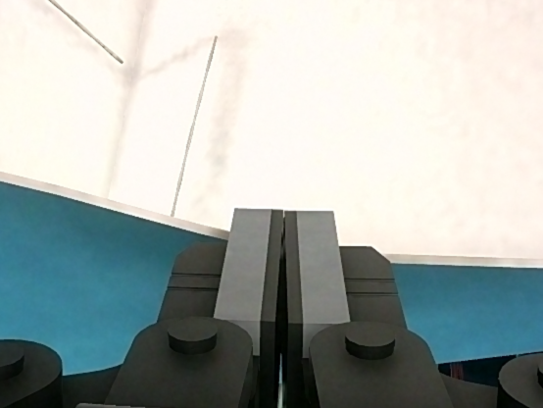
If the end effector travels 63 millimeters straight along where it's pointed, does it stop short of the surface at <539, 336>? Reply YES or NO.
Answer: NO
Seen from my wrist camera, is the surface at <539, 336> above or below my line, and how far?
Answer: down: 24 millimeters
left or right of the jaws: the surface at <539, 336>
Answer: right
